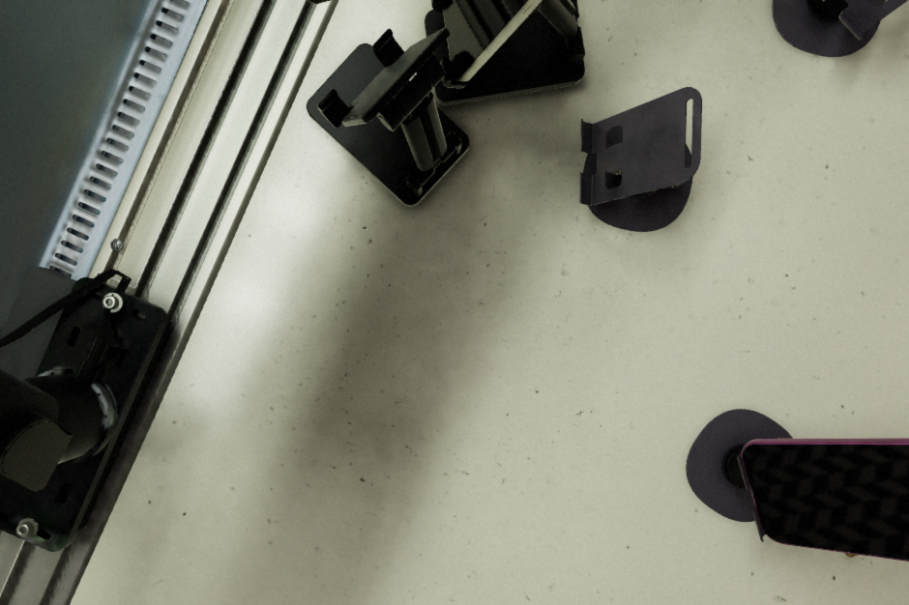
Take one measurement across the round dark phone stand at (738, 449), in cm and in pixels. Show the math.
Physical span: about 8.5 cm
Edge pixels: (721, 515), (750, 409)
Apparent span = sqrt((750 - 721)^2 + (515 - 409)^2) = 110 px
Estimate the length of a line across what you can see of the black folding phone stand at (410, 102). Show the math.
Physical span: about 11.4 cm
Edge pixels: (354, 50), (464, 153)
Apparent span = sqrt((464 - 354)^2 + (153 - 50)^2) = 151 px
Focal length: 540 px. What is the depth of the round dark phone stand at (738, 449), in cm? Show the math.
Distance from the camera = focal length * physical span / apparent span = 540 * 8.5 / 110 = 41.7 cm
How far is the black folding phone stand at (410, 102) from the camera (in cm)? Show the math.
Distance from the camera = focal length * physical span / apparent span = 540 * 11.4 / 151 = 40.8 cm
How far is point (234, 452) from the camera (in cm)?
42.4
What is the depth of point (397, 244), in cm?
41.9
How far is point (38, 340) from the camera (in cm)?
40.6
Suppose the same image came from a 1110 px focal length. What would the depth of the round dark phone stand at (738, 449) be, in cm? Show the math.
Distance from the camera = focal length * physical span / apparent span = 1110 * 8.5 / 110 = 85.8 cm
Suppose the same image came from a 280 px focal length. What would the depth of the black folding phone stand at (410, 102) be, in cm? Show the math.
Distance from the camera = focal length * physical span / apparent span = 280 * 11.4 / 151 = 21.1 cm
